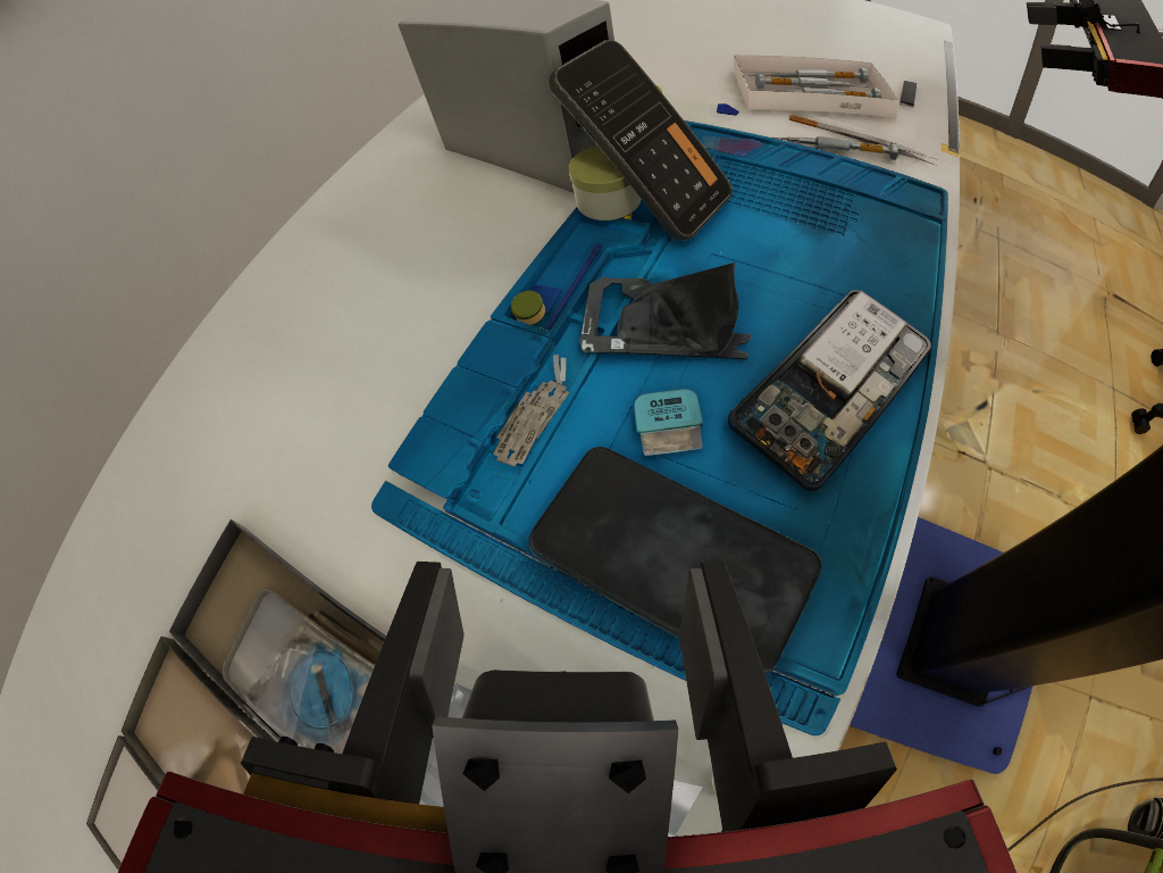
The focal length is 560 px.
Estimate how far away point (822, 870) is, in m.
0.061
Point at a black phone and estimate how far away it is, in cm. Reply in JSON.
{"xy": [612, 85], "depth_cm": 35.9}
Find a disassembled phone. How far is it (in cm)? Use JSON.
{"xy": [805, 414], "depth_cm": 31.7}
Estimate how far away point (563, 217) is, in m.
0.443
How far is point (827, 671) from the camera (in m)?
0.256
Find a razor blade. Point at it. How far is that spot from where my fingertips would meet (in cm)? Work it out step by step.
Where the fingertips would meet: pixel (570, 605), depth: about 14.6 cm
Razor blade: pixel (519, 451), depth: about 33.6 cm
Ahead = object depth - fingertip depth = 33.6 - 14.6 = 19.0 cm
Right of the fingertips: about -3.4 cm
Down from the fingertips: about -3.6 cm
Distance = sqrt(ahead^2 + right^2 + down^2) = sqrt(19.0^2 + (-3.4)^2 + (-3.6)^2) = 19.6 cm
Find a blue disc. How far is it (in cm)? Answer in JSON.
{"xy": [318, 671], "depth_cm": 28.2}
